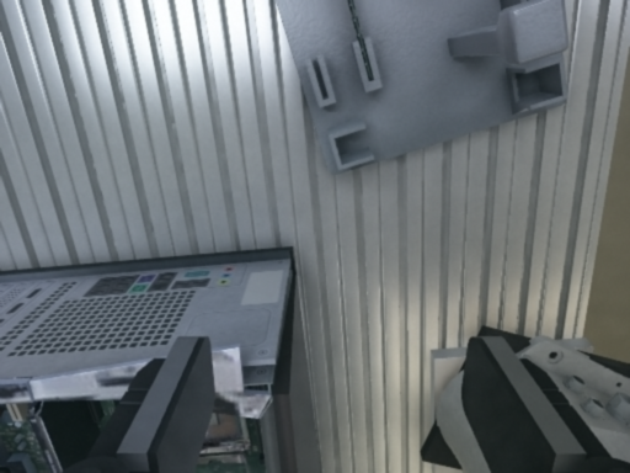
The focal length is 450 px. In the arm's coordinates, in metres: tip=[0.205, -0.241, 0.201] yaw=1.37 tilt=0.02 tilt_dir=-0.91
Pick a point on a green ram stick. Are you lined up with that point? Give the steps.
Green ram stick: at (361, 42)
Spot straight below the gripper: (325, 148)
Error right in the picture ~ 0.026 m
Error up in the picture ~ 0.084 m
Picture right, in the arm's axes = (cos(yaw), sin(yaw)) = (cos(1.37), sin(1.37)) = (0.199, 0.980)
Picture up, in the arm's axes = (-sin(yaw), cos(yaw)) = (-0.980, 0.199)
Move = error right * picture right + error up * picture up = 0.026 * (0.199, 0.980) + 0.084 * (-0.980, 0.199) = (-0.077, 0.042) m
Goal = tip + move = (0.205, -0.241) + (-0.077, 0.042) = (0.128, -0.199) m
Length of the move = sqrt((-0.077)**2 + 0.042**2) = 0.088 m
Lined up (within 0.02 m)? 0.088 >= 0.02, so no
